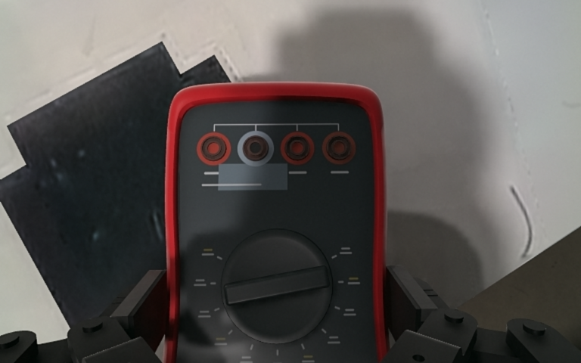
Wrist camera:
The z-distance from the camera to point (315,41) is 0.240 meters.
Point (59,314) has a depth from the camera of 0.213 meters.
The distance from the camera to point (477,15) comes out to 0.247 meters.
Point (315,41) lies at a distance from point (274,138) of about 0.124 meters.
